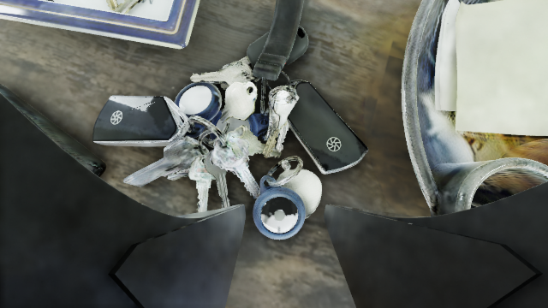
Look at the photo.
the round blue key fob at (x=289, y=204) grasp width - 6cm
